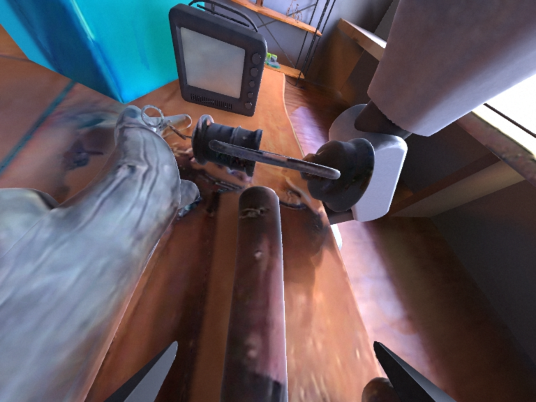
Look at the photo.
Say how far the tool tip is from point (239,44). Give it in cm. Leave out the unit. 44.2
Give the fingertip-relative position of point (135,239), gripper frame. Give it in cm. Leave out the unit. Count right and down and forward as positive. -12.4, -3.0, +6.5
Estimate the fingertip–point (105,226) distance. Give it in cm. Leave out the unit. 15.1
